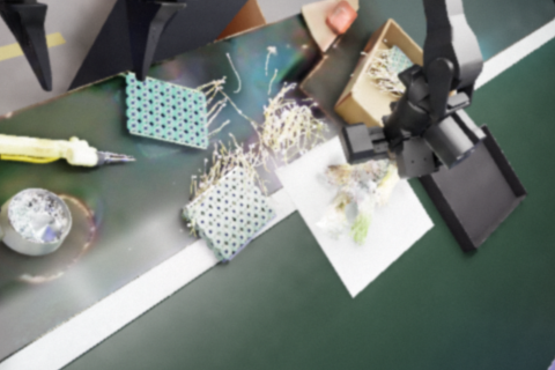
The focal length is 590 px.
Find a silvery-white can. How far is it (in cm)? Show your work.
Location: (24, 217)
Edge pixels: (26, 189), (43, 254)
Size in the image = sqrt((43 - 26)^2 + (254 - 189)^2) = 67 px
Real size: about 8.0 cm
Depth = focal length * real size / size in the image = 590 * 8.0 / 67 = 70.4 cm
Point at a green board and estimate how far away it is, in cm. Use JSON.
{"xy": [156, 98], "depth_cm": 86.9}
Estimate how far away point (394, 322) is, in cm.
102.8
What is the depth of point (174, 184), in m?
0.86
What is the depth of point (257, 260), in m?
0.90
